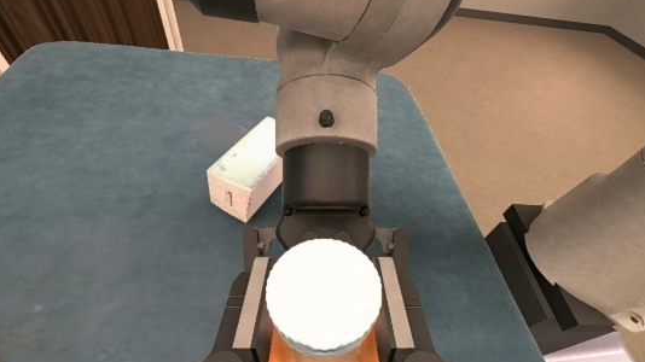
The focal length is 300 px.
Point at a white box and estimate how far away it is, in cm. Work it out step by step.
Position in the image: (234, 174)
Endpoints: (230, 148), (272, 190)
Size in pixels = √((272 - 230)² + (190 - 148)²) = 59 px
Real size ≈ 7.2 cm
Depth = focal length × real size / size in pixels = 300 × 7.2 / 59 = 36.6 cm
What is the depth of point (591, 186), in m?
0.336
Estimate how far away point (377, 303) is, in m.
0.095
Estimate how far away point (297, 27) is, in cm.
17.9
